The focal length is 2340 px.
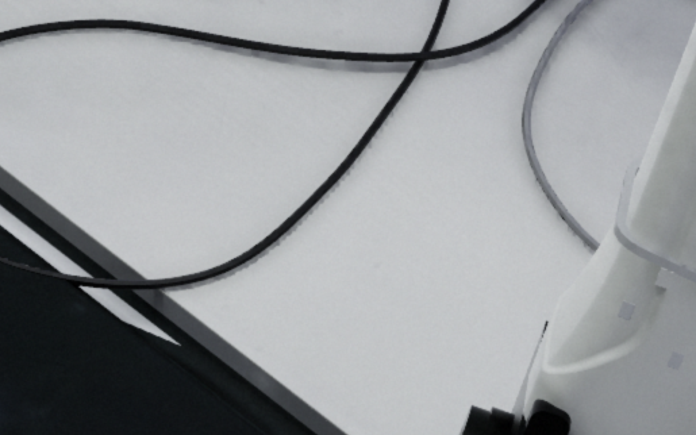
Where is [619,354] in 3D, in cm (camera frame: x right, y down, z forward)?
(7.3, 3.7, 62.8)

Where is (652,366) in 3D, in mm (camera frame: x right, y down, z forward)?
(81, 40, 627)

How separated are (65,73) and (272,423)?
0.567 ft

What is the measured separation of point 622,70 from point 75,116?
0.23 meters

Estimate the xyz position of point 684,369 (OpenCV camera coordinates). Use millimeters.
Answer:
(90, 41, 626)

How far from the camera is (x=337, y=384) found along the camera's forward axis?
84.6 cm

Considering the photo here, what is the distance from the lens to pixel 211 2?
962mm

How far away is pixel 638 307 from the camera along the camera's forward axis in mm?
622

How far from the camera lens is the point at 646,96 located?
3.197 ft

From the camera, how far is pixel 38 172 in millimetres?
885

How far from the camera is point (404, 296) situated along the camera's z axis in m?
0.88

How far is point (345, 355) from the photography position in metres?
0.85

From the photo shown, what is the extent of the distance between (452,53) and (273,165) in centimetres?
9.9

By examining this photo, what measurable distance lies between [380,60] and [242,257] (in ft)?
0.40

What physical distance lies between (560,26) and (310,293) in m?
0.19

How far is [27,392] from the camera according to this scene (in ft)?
2.67

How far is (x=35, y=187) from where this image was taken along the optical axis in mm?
880
